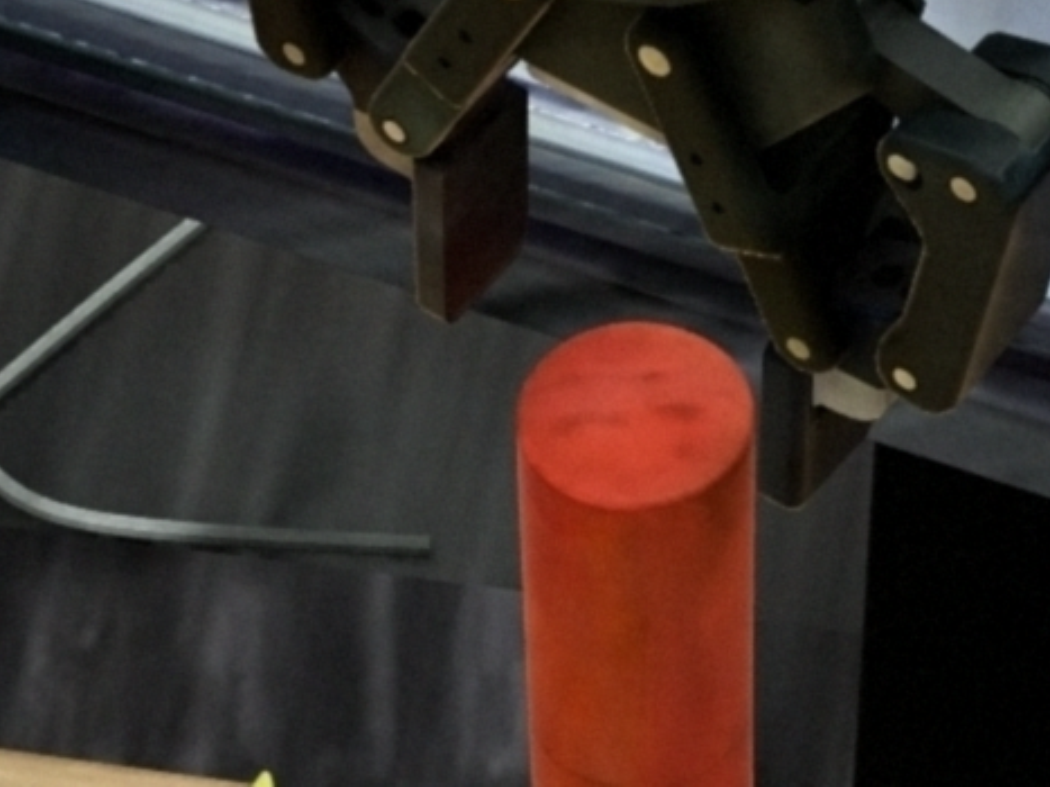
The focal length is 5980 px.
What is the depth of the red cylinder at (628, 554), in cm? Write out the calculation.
True span ~ 3.7 cm
Endpoints: (522, 554), (753, 554)
Span in pixels = 753 - 522 = 231 px
Distance from the camera = focal length * true span / span in pixels = 5980 * 3.7 / 231 = 95.8 cm
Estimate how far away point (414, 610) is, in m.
2.312
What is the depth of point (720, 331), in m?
1.296
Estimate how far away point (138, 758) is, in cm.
226.0
